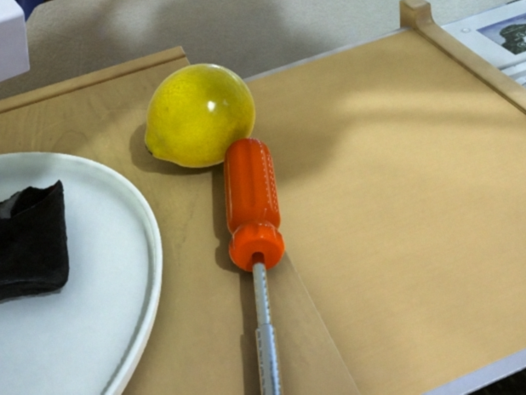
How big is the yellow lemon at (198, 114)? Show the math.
Actual size ~ 6.8 cm
Edges: (147, 111), (254, 119)
Apparent size = sqrt((254 - 147)**2 + (119 - 111)**2) = 107 px
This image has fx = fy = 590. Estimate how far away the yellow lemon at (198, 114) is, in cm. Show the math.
Depth = focal length * actual size / apparent size = 590 * 6.8 / 107 = 37.5 cm
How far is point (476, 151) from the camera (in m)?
0.425
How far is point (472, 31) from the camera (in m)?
0.728
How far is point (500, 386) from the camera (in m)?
0.983
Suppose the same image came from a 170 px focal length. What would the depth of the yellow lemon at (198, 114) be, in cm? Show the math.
Depth = focal length * actual size / apparent size = 170 * 6.8 / 107 = 10.8 cm
